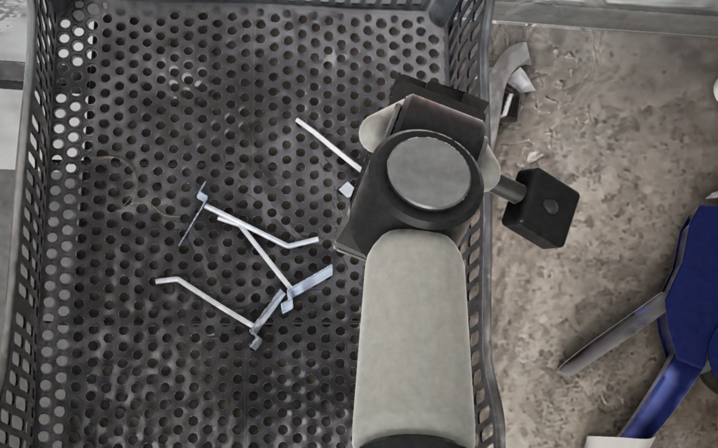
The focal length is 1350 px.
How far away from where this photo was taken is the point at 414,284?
0.683m

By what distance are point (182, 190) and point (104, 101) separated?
0.111 meters

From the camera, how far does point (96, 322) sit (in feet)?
3.888

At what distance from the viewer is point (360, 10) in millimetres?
1288

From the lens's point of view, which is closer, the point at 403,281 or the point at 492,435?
the point at 403,281

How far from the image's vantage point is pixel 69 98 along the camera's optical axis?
123.3 centimetres

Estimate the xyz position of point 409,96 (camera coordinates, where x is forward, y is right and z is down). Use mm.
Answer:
(783, 29, -74)

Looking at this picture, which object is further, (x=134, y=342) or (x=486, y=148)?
(x=134, y=342)

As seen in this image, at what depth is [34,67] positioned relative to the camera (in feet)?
3.569

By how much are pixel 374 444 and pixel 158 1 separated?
725 millimetres

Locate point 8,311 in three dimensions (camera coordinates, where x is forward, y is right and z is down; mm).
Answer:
(1036, -270, 67)

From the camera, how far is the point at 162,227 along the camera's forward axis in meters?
1.213

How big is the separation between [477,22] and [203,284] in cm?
33.5

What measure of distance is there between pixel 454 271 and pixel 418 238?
0.025 metres

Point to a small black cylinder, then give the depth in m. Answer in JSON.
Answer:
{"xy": [512, 102], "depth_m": 1.265}

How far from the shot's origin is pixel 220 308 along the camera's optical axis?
46.86 inches

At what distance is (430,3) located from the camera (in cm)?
127.5

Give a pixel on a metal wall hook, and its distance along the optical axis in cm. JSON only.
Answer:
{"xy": [240, 224], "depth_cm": 121.1}

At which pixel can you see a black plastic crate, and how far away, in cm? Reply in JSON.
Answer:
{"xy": [431, 12], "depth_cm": 129.2}

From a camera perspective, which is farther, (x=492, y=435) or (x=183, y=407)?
(x=183, y=407)
